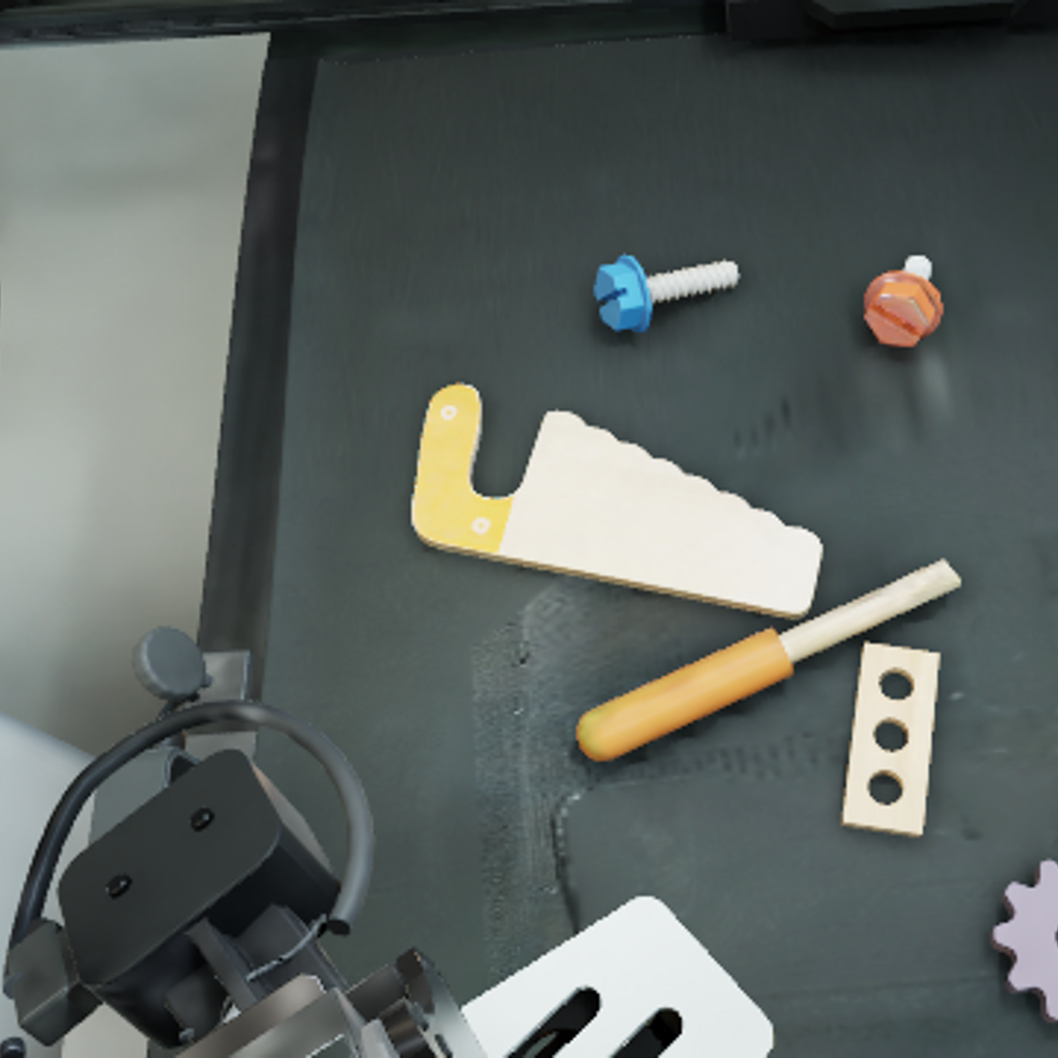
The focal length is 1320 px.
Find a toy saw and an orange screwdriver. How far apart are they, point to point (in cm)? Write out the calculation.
Toy saw: pixel (580, 518), depth ~ 52.9 cm
Orange screwdriver: pixel (753, 659), depth ~ 48.5 cm
Difference across the image ~ 8.6 cm
Depth difference = 52.9 - 48.5 = 4.4 cm
Distance = sqrt(difference across the image**2 + depth difference**2) = sqrt(8.6**2 + 4.4**2) = 9.7 cm
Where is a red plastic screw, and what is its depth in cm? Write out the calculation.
Pixel: (915, 301)
Edges: (886, 273), (925, 337)
Apparent size = sqrt((925 - 886)**2 + (337 - 273)**2) = 75 px
Physical size ~ 3.2 cm
Depth = focal length * physical size / apparent size = 1320 * 3.2 / 75 = 56.3 cm
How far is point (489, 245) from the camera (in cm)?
60.4
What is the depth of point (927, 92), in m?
0.646
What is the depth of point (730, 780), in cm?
48.5
